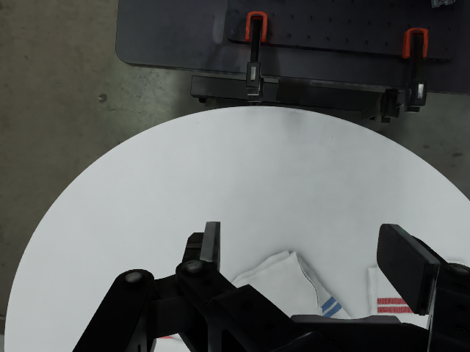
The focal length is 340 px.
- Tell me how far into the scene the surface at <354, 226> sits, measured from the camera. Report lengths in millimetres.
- 552 mm
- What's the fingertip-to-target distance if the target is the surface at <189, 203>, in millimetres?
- 421 mm
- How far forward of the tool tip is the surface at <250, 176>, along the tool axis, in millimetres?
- 387 mm
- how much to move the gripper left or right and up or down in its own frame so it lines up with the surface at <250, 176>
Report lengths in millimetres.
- right: 8 mm and down: 81 mm
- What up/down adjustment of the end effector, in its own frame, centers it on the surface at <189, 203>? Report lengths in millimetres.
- down: 128 mm
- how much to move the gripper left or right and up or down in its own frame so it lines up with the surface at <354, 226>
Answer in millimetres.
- right: 174 mm and down: 155 mm
